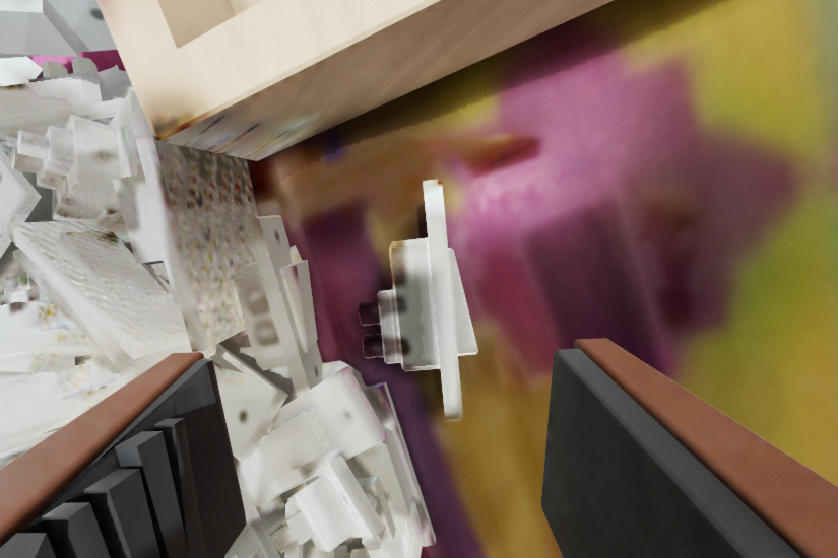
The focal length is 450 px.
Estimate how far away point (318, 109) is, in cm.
10.6
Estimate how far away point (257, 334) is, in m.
0.13
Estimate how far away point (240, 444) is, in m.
0.13
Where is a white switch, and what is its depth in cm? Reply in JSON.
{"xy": [433, 295], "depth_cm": 10.6}
